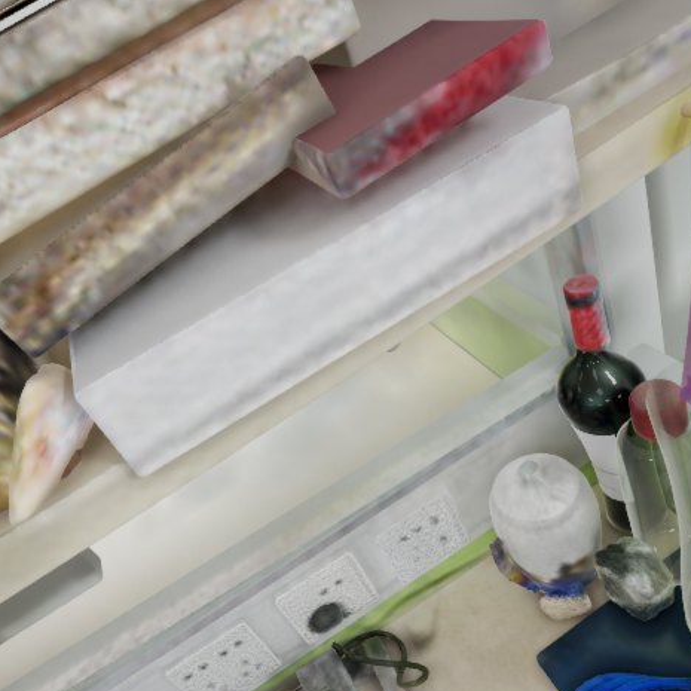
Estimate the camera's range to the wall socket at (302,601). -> 0.620 m.
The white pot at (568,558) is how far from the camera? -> 0.585 m.
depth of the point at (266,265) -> 0.220 m.
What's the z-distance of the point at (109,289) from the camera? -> 0.224 m.
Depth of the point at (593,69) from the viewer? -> 0.259 m.
